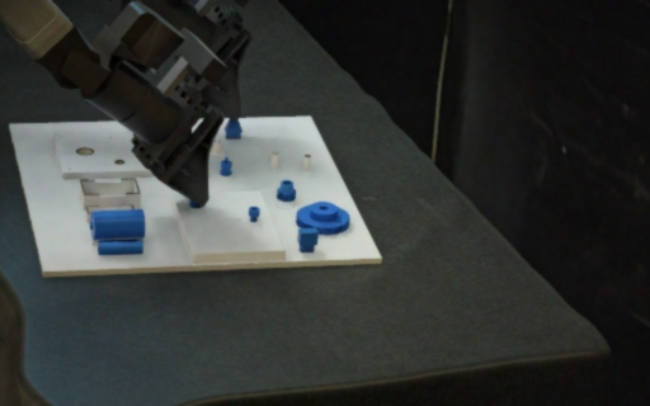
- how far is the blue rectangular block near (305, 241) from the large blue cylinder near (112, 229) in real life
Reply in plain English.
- Measured in 3D, the distance from the large blue cylinder near (112, 229) to the blue rectangular block near (305, 241) is 22 cm.
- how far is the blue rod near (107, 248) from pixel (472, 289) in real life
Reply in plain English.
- Measured in 3D, the distance from pixel (472, 289) to the blue rod near (107, 248) is 41 cm.
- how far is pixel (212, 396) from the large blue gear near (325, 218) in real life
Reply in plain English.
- Measured in 3D, the distance from the large blue gear near (325, 218) to pixel (212, 396) is 39 cm.
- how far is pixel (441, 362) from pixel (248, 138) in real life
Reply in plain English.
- Measured in 3D, the distance from pixel (248, 138) to pixel (441, 362) is 55 cm.
